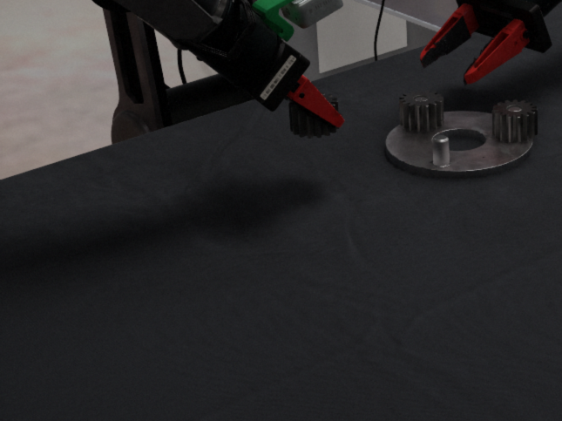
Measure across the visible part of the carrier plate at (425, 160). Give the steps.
Physical span: about 13.7 cm
Opposite edges: (385, 144), (532, 144)
Span in the image = 532 - 385 = 147 px
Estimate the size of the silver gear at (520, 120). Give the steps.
Physical span: about 4.2 cm
Opposite edges: (492, 120), (537, 120)
Span in the image = 537 - 492 = 45 px
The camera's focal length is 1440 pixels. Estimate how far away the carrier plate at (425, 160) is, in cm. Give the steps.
Depth = focal length * physical span / span in the image = 1440 * 13.7 / 147 = 134.2 cm
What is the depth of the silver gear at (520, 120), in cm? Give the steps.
Depth = focal length * physical span / span in the image = 1440 * 4.2 / 45 = 134.4 cm
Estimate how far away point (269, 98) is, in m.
1.146
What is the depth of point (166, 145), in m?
1.368
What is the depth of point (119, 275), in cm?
113.6
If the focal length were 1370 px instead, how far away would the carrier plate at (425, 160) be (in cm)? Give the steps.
Depth = focal length * physical span / span in the image = 1370 * 13.7 / 147 = 127.7 cm
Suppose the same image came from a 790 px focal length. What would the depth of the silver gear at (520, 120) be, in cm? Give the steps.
Depth = focal length * physical span / span in the image = 790 * 4.2 / 45 = 73.7 cm
